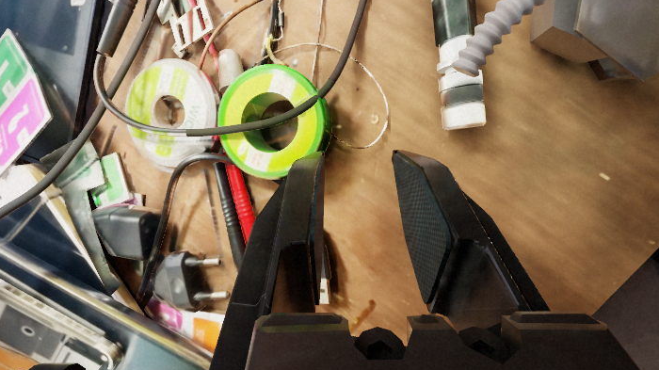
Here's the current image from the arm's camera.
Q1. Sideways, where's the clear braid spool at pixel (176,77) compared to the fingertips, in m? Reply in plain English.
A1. Lining my fingers up with the clear braid spool at pixel (176,77) takes a sideways move of 0.09 m left.

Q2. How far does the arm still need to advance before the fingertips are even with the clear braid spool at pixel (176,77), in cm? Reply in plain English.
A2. Along where the gripper points, the separation between its tips and the clear braid spool at pixel (176,77) is 5 cm.

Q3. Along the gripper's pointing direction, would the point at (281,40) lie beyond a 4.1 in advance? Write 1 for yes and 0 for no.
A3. 0

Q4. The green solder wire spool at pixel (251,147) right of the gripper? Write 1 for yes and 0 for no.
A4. 0

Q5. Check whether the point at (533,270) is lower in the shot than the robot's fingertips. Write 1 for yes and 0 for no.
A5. 1.

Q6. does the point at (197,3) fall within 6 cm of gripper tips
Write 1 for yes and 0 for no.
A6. 0

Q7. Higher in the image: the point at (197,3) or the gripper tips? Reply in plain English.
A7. The point at (197,3) is higher in the image.

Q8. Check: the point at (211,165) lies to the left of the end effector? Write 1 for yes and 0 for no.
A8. 1

